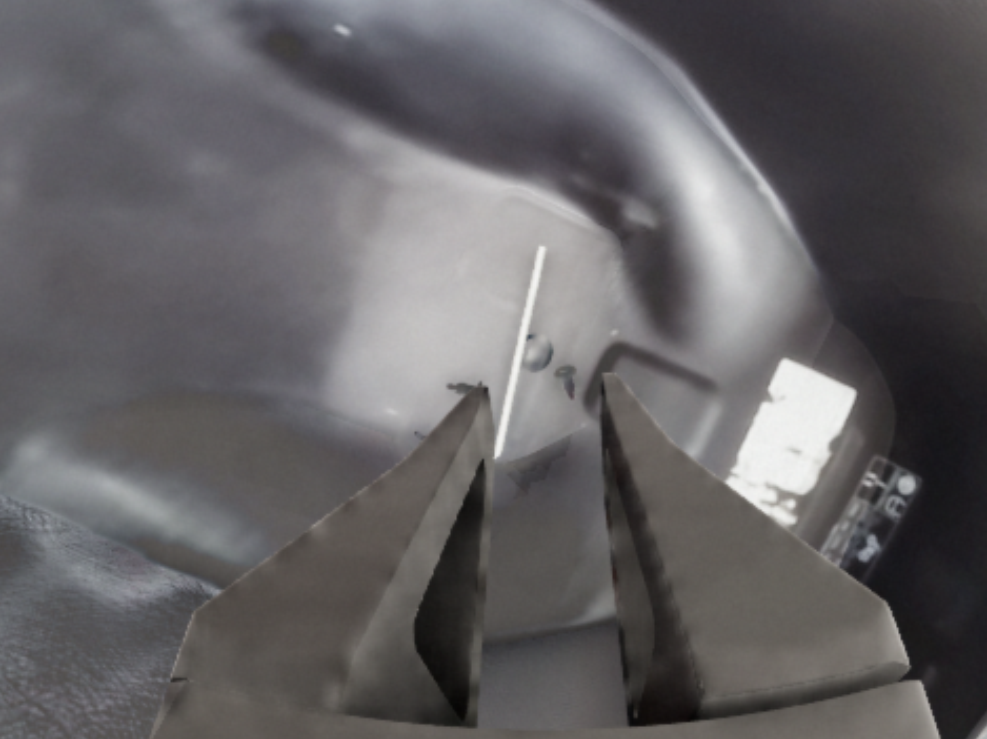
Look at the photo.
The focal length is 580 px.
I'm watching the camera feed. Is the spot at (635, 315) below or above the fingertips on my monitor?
Above.
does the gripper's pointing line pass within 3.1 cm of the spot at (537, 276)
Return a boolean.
False
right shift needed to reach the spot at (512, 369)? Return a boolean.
False
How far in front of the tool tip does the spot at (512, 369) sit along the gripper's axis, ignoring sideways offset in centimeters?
13.5 cm.
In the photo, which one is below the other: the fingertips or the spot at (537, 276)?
The fingertips.
